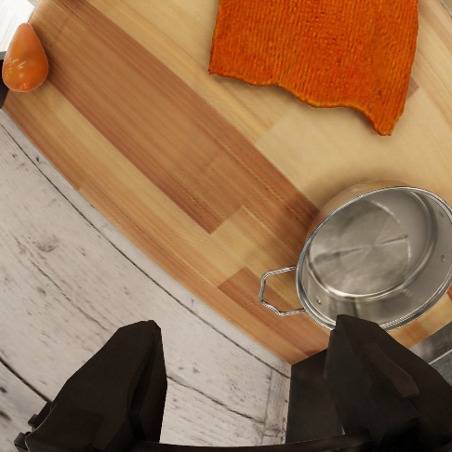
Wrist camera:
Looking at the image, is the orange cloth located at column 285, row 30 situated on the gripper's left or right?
right
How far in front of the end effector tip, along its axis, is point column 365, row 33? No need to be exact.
4 cm
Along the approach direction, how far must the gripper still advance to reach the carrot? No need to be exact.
7 cm
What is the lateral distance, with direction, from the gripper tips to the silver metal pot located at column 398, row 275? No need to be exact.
11 cm to the right
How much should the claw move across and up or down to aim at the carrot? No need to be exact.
13 cm to the left and 13 cm up
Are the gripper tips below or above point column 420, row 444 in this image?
above
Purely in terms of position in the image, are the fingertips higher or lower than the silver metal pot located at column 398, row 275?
lower
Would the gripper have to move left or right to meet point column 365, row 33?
right
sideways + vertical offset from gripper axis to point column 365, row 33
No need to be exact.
6 cm to the right and 12 cm up
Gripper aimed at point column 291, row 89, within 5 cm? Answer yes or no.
no
